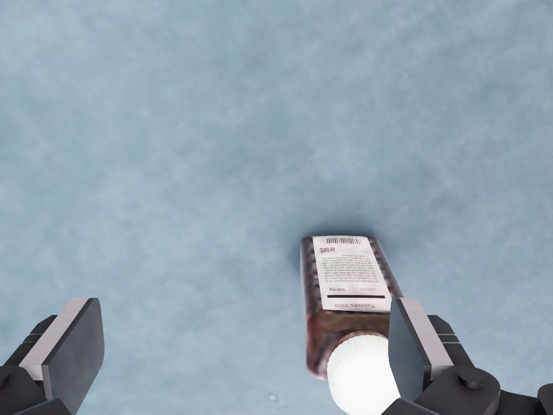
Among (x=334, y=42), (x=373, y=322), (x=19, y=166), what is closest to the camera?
(x=373, y=322)

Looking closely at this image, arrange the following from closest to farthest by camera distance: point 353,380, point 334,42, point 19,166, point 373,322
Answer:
point 353,380, point 373,322, point 334,42, point 19,166

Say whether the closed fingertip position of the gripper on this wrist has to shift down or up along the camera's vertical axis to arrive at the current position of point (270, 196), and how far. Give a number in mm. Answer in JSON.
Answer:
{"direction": "up", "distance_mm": 42}

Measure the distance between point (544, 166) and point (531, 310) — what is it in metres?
0.12

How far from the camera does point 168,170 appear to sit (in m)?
0.40

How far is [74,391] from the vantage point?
5.54 inches

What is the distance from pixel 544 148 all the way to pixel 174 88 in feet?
0.88

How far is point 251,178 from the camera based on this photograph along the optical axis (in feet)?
1.33

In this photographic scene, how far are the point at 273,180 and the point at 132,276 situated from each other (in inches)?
5.38

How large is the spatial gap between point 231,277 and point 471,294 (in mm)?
190

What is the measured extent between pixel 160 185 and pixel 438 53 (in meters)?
0.22

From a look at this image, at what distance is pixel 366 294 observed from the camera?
32.5 centimetres

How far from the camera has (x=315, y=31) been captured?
1.221 ft

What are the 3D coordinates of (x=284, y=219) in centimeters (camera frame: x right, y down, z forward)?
(0.6, 0.9, 41.6)

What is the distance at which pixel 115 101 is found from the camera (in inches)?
15.28

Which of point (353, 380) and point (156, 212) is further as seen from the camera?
point (156, 212)

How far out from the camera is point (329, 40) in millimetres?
374

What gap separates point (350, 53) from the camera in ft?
1.24

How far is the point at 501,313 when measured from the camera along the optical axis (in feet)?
1.45

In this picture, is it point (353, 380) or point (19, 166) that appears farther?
point (19, 166)

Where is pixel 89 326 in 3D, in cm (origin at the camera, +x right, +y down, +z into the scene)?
(-5.2, 3.3, 15.2)

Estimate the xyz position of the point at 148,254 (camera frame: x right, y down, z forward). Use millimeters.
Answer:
(-99, 36, 426)

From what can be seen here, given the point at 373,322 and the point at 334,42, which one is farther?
the point at 334,42

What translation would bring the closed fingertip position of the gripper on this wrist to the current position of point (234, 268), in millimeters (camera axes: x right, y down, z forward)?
(-24, 14, 261)

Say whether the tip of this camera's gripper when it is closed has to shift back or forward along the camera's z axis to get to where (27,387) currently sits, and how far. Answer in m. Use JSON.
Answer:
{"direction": "back", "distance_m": 0.054}

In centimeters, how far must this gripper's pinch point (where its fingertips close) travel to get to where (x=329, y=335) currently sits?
13.7

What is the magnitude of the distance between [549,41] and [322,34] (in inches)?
6.07
